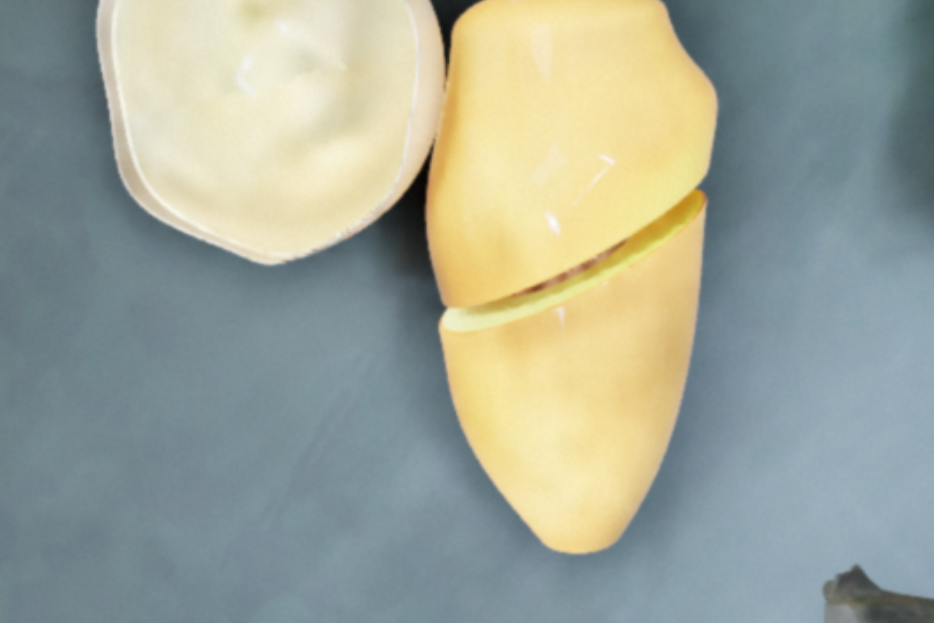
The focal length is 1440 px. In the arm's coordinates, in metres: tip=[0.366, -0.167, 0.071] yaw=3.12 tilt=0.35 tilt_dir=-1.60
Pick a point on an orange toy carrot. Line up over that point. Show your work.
Orange toy carrot: at (535, 126)
Going straight down, the gripper lands at: (545, 529)
Error right in the picture ≈ 0.001 m
Error up in the picture ≈ 0.051 m
Picture right, in the arm's axes = (cos(yaw), sin(yaw)) = (cos(3.12), sin(3.12)) = (-1.000, 0.022)
Picture up, in the arm's axes = (-sin(yaw), cos(yaw)) = (-0.022, -1.000)
Move = error right * picture right + error up * picture up = 0.001 * (-1.000, 0.022) + 0.051 * (-0.022, -1.000) = (-0.002, -0.051) m
Goal = tip + move = (0.366, -0.167) + (-0.002, -0.051) = (0.364, -0.218) m
Length of the move = sqrt((-0.002)^2 + (-0.051)^2) = 0.051 m
Lined up already (within 0.02 m)? 0.051 >= 0.02, so no
